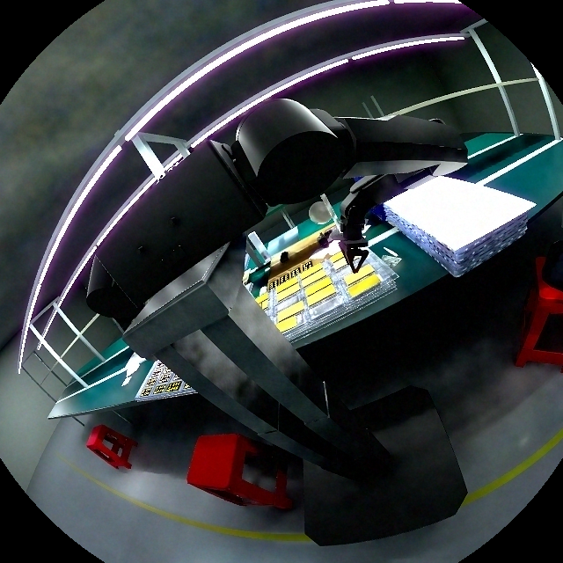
<question>what is the distance from camera to the clear plastic tray seen at (307, 314) minus the distance to the surface at (385, 160)
1. 24.2 centimetres 2. 44.3 centimetres</question>
<answer>2.</answer>
<question>what is the distance from camera to the red stool seen at (223, 450) minus the distance to the surface at (240, 171)
1. 83.6 centimetres 2. 54.0 centimetres</question>
<answer>2.</answer>
<question>what is the distance from camera to the surface at (273, 88) minus the distance to the surface at (294, 378)
1. 78.2 centimetres 2. 42.7 centimetres</question>
<answer>1.</answer>
<question>what is the distance from camera to the surface at (424, 425) minus the distance to the surface at (215, 157)
1. 19.0 centimetres 2. 4.1 centimetres 3. 8.8 centimetres 4. 41.3 centimetres</question>
<answer>4.</answer>
<question>Compute the norm of the vector from the surface at (215, 157) to the clear plastic tray seen at (307, 314).
1. 26.9 centimetres 2. 57.4 centimetres 3. 261.4 centimetres 4. 122.5 centimetres</question>
<answer>2.</answer>
<question>Distance of the surface at (276, 117) from the lens?
1. 33.5 centimetres 2. 14.2 centimetres 3. 21.8 centimetres 4. 9.2 centimetres</question>
<answer>3.</answer>
<question>How far is the red stool seen at (223, 450) away from the surface at (385, 160)?
1. 18.6 centimetres 2. 114.2 centimetres 3. 62.4 centimetres 4. 34.1 centimetres</question>
<answer>2.</answer>
